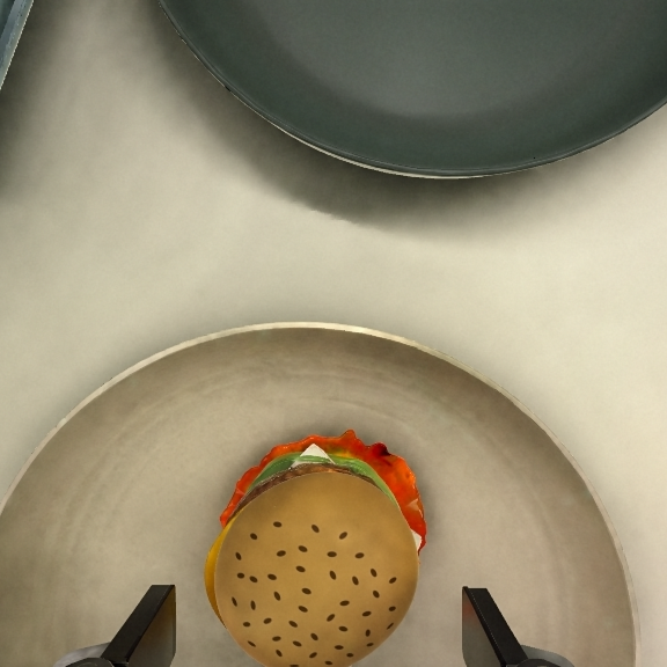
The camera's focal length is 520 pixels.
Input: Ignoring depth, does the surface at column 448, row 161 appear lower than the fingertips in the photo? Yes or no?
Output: no
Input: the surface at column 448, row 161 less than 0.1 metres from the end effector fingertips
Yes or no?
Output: no
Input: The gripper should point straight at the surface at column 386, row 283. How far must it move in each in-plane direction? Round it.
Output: right 0.03 metres; up 0.11 metres
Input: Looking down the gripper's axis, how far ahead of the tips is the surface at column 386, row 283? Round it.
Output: 0.06 metres
